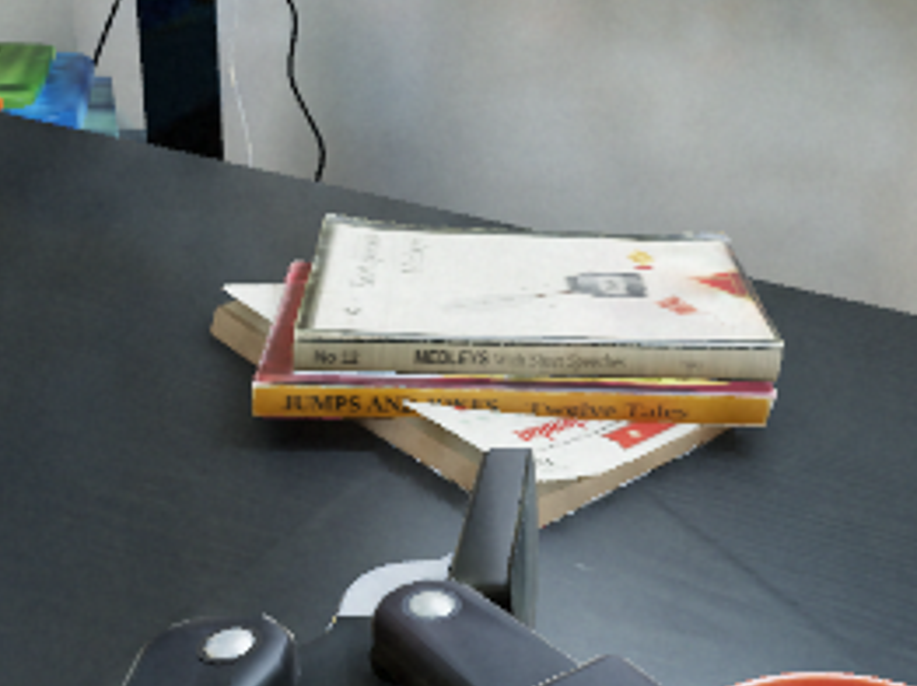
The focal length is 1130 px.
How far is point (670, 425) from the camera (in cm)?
41.3
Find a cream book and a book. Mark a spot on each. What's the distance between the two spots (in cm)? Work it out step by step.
Cream book: at (463, 316), depth ≈ 41.7 cm
Book: at (614, 453), depth ≈ 39.0 cm
Difference across the image ≈ 7.2 cm
Depth difference = 41.7 - 39.0 = 2.7 cm
Total distance = sqrt(difference across the image^2 + depth difference^2) = sqrt(7.2^2 + 2.7^2) = 7.7 cm
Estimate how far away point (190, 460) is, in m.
0.386
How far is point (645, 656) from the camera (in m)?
0.316
